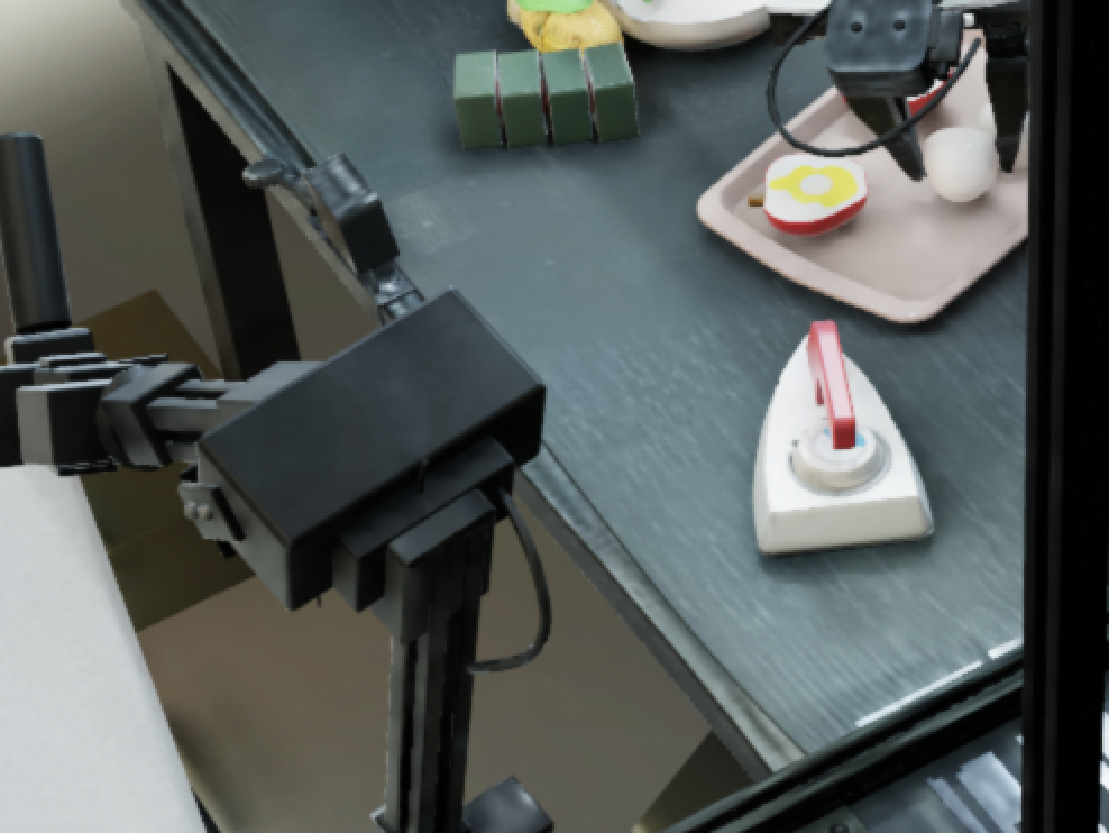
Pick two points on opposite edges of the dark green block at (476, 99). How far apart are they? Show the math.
Physical size ≈ 4.9 cm
Edges: (472, 54), (482, 147)
Size in pixels = √((482 − 472)² + (147 − 54)²) = 94 px
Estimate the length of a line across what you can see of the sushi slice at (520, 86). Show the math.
Physical size ≈ 4.9 cm
Edges: (517, 51), (527, 145)
Size in pixels = √((527 − 517)² + (145 − 51)²) = 95 px
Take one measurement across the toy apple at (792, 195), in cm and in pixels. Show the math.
Physical size ≈ 5.9 cm
Edges: (749, 195), (868, 195)
Size in pixels = 868 − 749 = 119 px
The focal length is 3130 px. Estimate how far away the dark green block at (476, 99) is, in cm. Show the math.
Distance = focal length × physical size ÷ size in pixels = 3130 × 4.9 ÷ 94 = 163.2 cm
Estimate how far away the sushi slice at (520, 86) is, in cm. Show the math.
Distance = focal length × physical size ÷ size in pixels = 3130 × 4.9 ÷ 95 = 161.4 cm
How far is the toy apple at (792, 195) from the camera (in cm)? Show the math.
Distance = focal length × physical size ÷ size in pixels = 3130 × 5.9 ÷ 119 = 155.2 cm
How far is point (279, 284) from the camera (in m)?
2.320
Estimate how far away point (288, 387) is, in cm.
94.0
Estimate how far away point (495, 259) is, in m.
1.588
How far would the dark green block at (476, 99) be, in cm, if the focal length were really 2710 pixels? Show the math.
Distance = focal length × physical size ÷ size in pixels = 2710 × 4.9 ÷ 94 = 141.3 cm
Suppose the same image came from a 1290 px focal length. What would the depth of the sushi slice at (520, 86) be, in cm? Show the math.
Distance = focal length × physical size ÷ size in pixels = 1290 × 4.9 ÷ 95 = 66.5 cm
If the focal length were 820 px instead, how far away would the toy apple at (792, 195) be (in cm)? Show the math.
Distance = focal length × physical size ÷ size in pixels = 820 × 5.9 ÷ 119 = 40.7 cm
